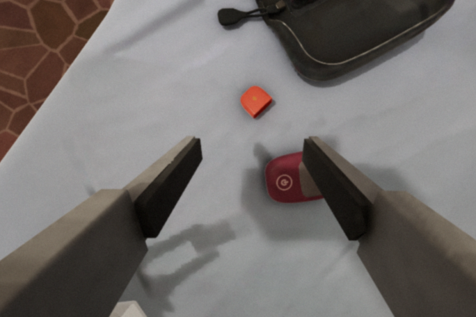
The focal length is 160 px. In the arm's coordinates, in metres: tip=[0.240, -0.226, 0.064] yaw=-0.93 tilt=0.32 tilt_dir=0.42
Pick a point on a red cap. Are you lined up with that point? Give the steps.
Red cap: at (256, 96)
Where the gripper would land: (245, 137)
Gap right in the image ≈ 0.010 m
Gap up in the image ≈ 0.042 m
Image right, in the arm's axes = (cos(yaw), sin(yaw)) = (cos(-0.93), sin(-0.93)) = (0.598, -0.802)
Image up, in the arm's axes = (-sin(yaw), cos(yaw)) = (0.802, 0.598)
Move = gap right × image right + gap up × image up = 0.010 × (0.598, -0.802) + 0.042 × (0.802, 0.598) = (0.040, 0.017) m
Target = tip + move = (0.240, -0.226) + (0.040, 0.017) = (0.280, -0.209) m
Length of the move = √(0.040² + 0.017²) = 0.043 m
Lined up (within 0.02 m)? 0.043 ≥ 0.02, so no
